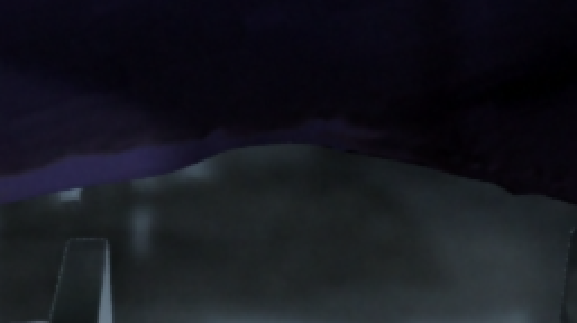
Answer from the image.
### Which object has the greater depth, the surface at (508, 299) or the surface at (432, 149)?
The surface at (508, 299).

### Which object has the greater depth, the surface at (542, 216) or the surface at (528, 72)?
The surface at (542, 216).

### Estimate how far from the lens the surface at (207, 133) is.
12.9 centimeters.

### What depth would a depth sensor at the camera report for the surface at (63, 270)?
13.6 centimeters.

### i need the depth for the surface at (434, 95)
13.2 centimeters.

